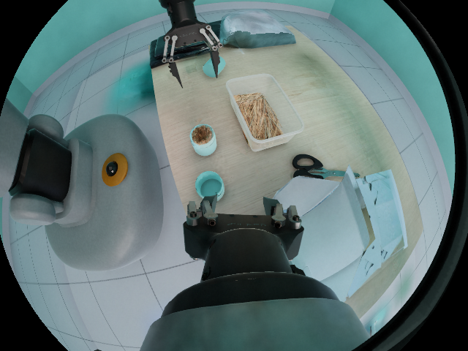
Along the tool axis, the blue holder at x=209, y=180 sits beyond the tool tip by 10.9 cm.
In the tool frame, the up-or-down offset from the tool line to the blue round toothpick holder at x=199, y=149 is 6.8 cm up.
Relative to my fingers, the black handled scissors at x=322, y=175 are on my right.
The fingertips would draw level with the black handled scissors after a forward move of 11.5 cm.
Aligning the TCP with the blue round toothpick holder at x=199, y=149 requires a shift to the left.
Depth-wise, along the approach, the clear plastic container at x=277, y=99 lies in front of the fingers by 15.7 cm.
To reach the blue holder at x=209, y=180, the hand has to go left.
